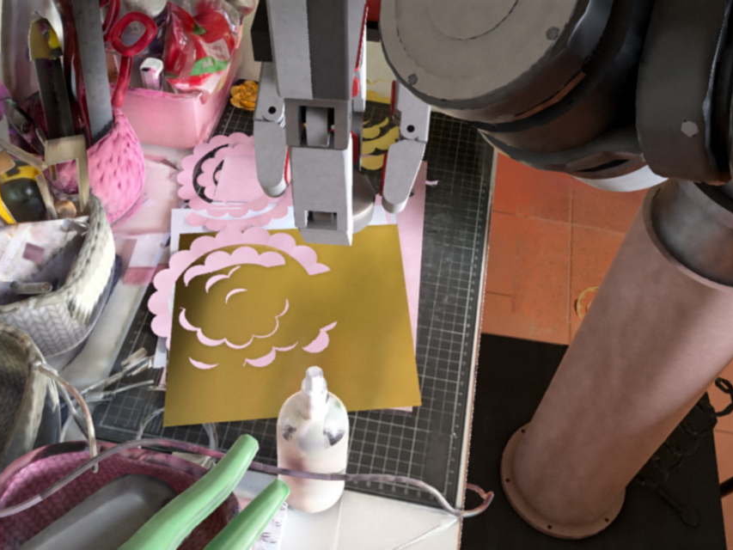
Input: How far does the camera sit from the white paper sheet located at column 178, row 215, in cm?
Output: That's 77.4 cm.
Input: Estimate the camera's range to the gold sheet located at column 370, row 320. (in cm)
Output: Maybe 71.2 cm.
Input: Which sits closer to the camera, the point at column 93, row 273 or the pink spiral paper flower located at column 254, row 234, in this frame?
Output: The point at column 93, row 273, it seems.
Input: For the log: distance between the gold sheet located at column 370, row 320 and the white paper sheet located at column 178, row 215, in cm?
Output: Roughly 22.4 cm in a straight line.
Input: Find the distance between the point at column 723, row 111 and the camera. (in cm)
Output: The depth is 22.9 cm.
Input: For this image, determine the depth of the point at column 207, row 390. (in cm)
Output: That's 65.9 cm.
Input: How far is the pink spiral paper flower located at column 254, row 234 away from the point at column 93, row 273, in cm?
Output: I get 16.5 cm.
